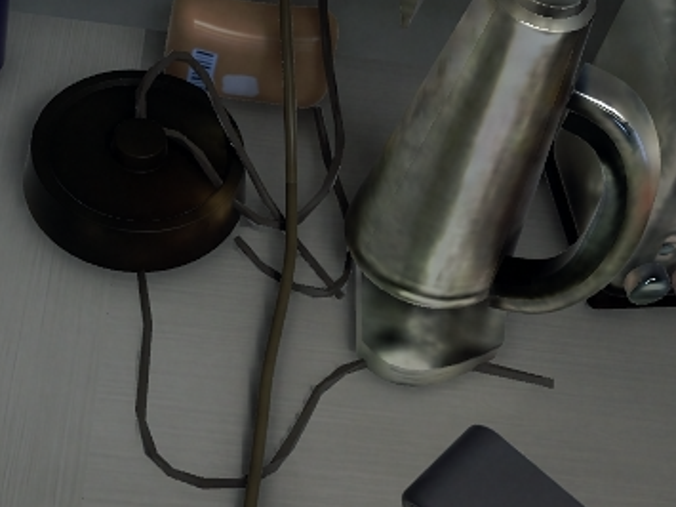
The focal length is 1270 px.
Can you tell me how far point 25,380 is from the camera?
783 mm

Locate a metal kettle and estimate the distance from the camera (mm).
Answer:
(532, 16), 676 mm

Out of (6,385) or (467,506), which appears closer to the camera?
(467,506)

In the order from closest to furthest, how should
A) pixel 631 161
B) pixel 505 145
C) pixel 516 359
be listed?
pixel 631 161, pixel 505 145, pixel 516 359

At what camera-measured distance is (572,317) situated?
0.889m

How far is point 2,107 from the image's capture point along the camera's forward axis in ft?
2.968

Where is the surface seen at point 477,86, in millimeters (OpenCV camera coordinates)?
(78, -94, 713)

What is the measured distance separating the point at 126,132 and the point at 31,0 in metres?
0.179

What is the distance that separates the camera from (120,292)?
0.832 m

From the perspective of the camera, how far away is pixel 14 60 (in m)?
0.933

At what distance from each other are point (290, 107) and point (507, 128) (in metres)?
0.194

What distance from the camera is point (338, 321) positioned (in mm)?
851

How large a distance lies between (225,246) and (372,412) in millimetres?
155

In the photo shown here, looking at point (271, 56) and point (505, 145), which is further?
point (271, 56)

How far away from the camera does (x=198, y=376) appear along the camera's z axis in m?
0.807

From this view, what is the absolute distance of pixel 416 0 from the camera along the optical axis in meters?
0.711

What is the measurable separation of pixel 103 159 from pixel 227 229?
0.315ft

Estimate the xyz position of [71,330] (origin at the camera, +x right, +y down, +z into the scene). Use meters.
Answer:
(-0.170, 0.049, 0.809)
